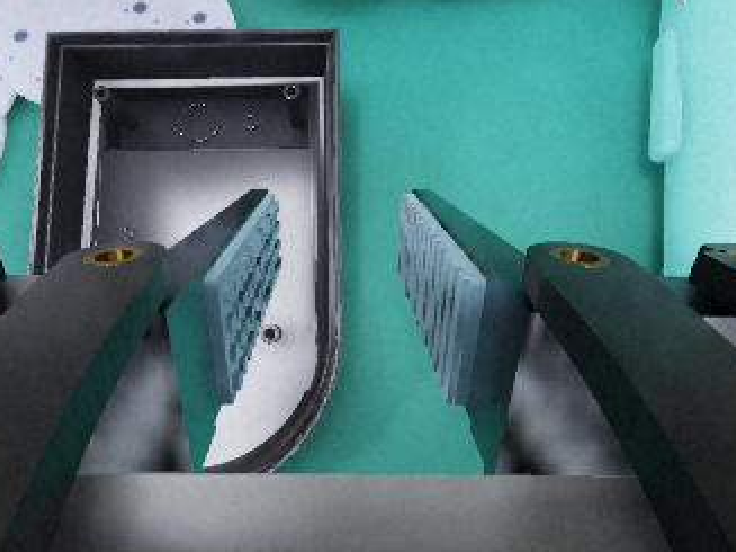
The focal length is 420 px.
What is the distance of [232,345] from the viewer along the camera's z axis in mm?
62

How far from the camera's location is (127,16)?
20.2 centimetres

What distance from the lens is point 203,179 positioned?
0.177m

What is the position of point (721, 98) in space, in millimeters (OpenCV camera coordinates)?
(136, -69, 177)

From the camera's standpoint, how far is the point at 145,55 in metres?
0.167

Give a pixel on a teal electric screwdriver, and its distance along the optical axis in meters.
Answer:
[707, 120], 0.178 meters

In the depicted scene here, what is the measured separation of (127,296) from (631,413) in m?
0.039

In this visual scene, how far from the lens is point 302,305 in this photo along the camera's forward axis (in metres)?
0.172

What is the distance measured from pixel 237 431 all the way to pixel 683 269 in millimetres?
183

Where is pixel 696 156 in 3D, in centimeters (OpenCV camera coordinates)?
(12.8, -4.6, 17.8)

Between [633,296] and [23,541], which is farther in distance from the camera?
[633,296]

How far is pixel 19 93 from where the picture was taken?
0.612 feet

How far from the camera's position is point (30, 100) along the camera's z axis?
0.187 metres

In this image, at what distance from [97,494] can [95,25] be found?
255 millimetres

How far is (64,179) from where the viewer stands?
0.521 feet

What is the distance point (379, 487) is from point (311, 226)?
0.160 m
